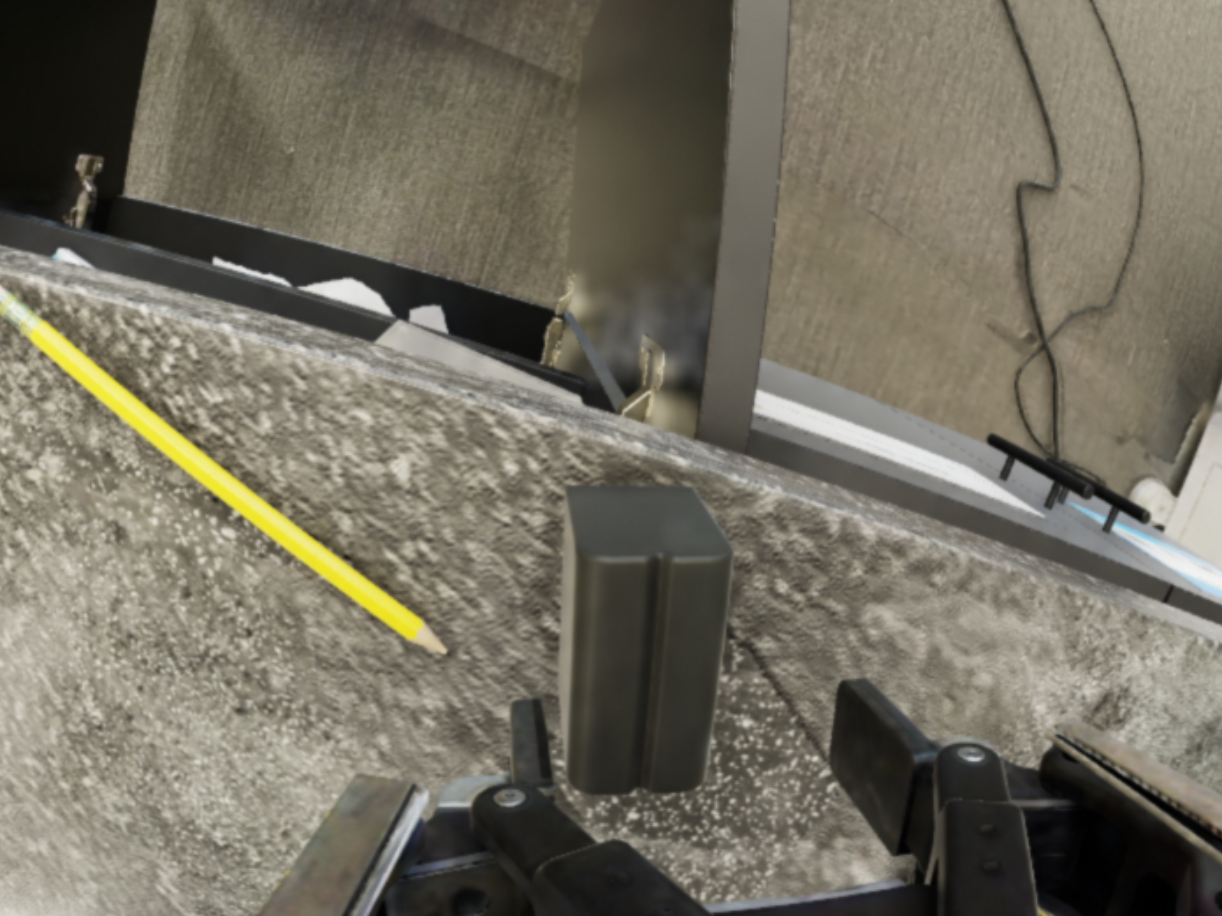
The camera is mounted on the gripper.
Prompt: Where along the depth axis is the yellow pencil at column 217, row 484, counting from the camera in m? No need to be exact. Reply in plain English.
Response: Maybe 0.24 m.

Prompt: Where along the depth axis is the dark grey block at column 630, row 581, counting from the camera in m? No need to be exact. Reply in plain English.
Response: Maybe 0.19 m.

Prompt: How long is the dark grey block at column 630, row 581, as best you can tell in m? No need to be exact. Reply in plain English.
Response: Maybe 0.08 m.

